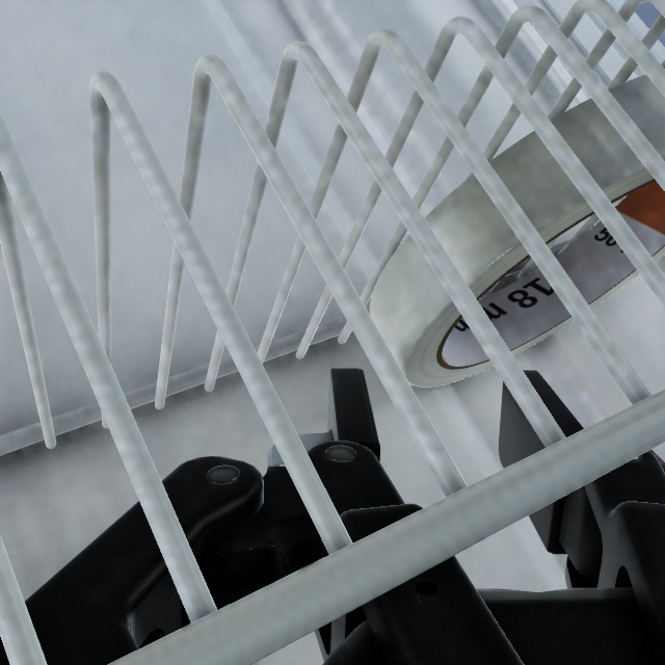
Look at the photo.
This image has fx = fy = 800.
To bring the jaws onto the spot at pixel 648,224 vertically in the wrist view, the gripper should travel 0.028 meters up.
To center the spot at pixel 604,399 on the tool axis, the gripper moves 0.062 meters right and 0.024 meters down.
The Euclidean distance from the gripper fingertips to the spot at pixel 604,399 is 0.086 meters.
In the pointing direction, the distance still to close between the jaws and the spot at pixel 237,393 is 0.036 meters.
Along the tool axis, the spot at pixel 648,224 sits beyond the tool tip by 0.056 meters.
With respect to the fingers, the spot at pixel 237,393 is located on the left.
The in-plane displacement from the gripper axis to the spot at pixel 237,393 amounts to 0.044 meters left and 0.011 meters down.
